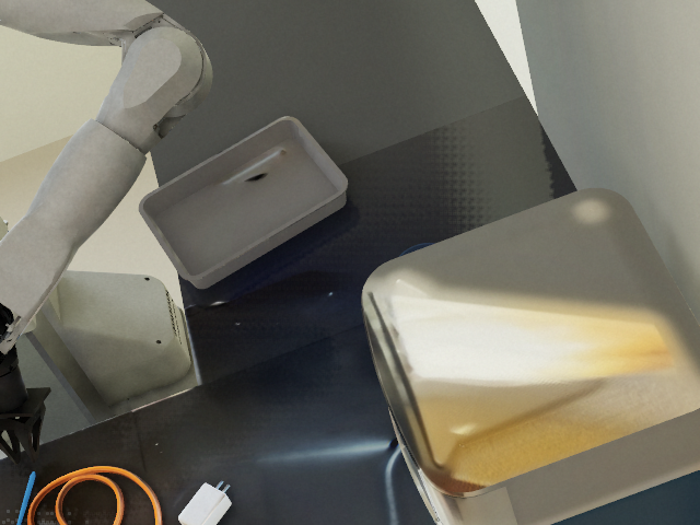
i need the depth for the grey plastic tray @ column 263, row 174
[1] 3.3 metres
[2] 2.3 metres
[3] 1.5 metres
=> 2
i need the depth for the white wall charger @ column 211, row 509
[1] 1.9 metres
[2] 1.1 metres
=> 1
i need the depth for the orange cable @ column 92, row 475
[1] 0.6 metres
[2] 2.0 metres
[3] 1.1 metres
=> 2
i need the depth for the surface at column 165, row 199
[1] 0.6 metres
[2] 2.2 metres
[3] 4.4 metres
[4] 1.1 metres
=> 2
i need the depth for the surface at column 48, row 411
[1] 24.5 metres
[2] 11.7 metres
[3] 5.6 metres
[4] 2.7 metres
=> 4
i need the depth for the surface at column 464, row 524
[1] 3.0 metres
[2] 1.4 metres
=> 2
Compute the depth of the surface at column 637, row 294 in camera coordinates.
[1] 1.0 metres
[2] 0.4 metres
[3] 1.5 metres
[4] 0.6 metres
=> 3
